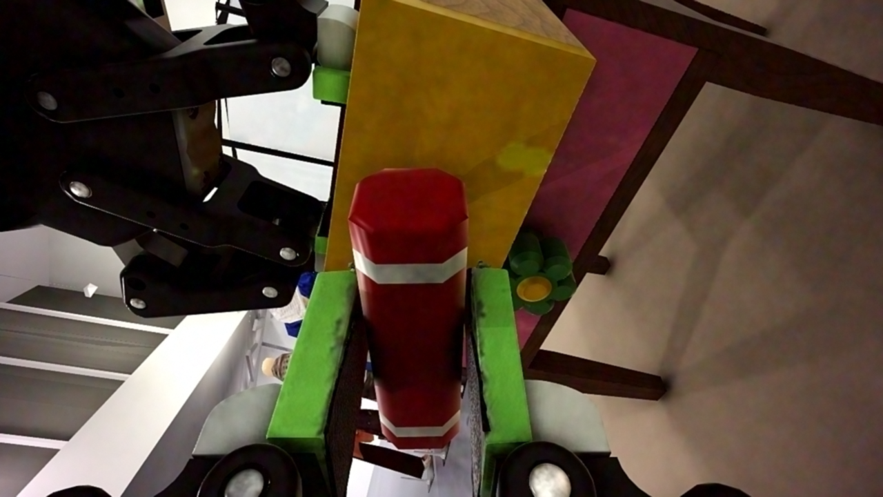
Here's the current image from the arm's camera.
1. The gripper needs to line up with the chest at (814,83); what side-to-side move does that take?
Right 5.8 inches
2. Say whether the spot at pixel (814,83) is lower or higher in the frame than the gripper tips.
Higher
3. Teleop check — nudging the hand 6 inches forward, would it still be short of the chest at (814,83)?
No
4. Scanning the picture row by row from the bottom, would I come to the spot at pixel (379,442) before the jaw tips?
Yes
